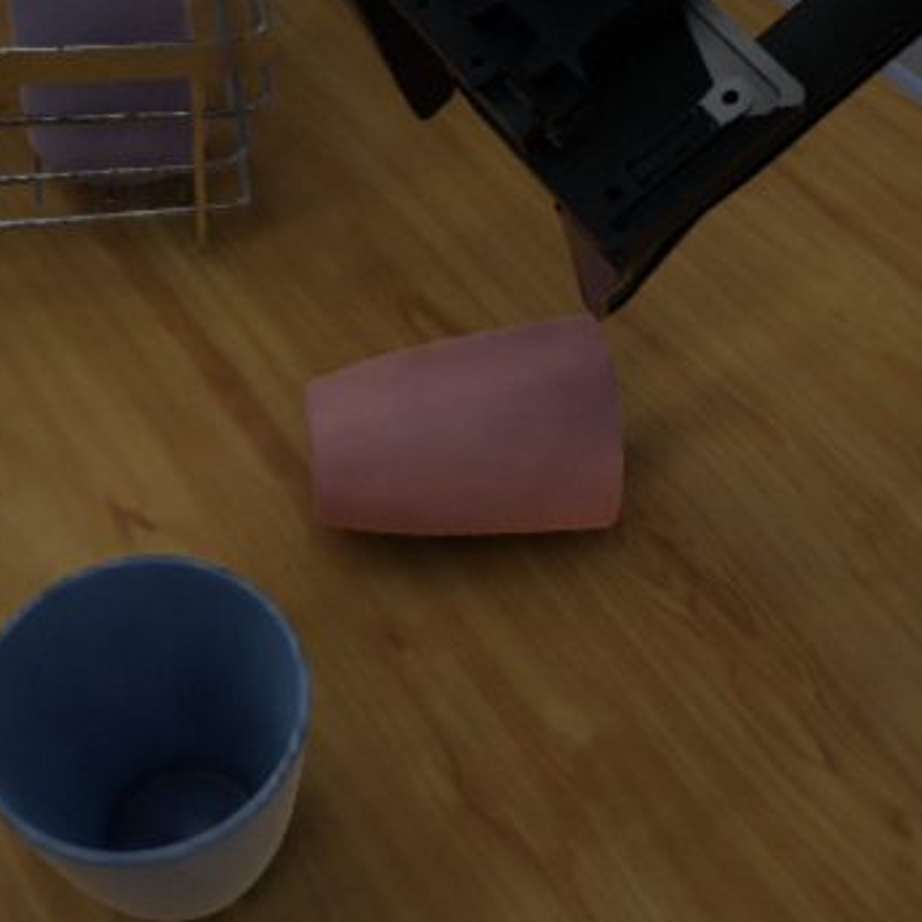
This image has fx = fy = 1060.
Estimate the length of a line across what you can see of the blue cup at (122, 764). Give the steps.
True span ≈ 8.1 cm
Opposite edges: (66, 878), (222, 567)
Apparent span = sqrt((222 - 66)^2 + (878 - 567)^2) = 348 px
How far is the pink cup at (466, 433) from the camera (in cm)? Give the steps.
True span ≈ 10.6 cm
Opposite edges: (309, 449), (620, 418)
Apparent span = sqrt((620 - 309)^2 + (449 - 418)^2) = 313 px
Depth = focal length * true span / apparent span = 1060 * 10.6 / 313 = 35.9 cm
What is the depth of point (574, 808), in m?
0.353
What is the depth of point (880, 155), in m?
0.571
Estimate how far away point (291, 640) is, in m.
0.259
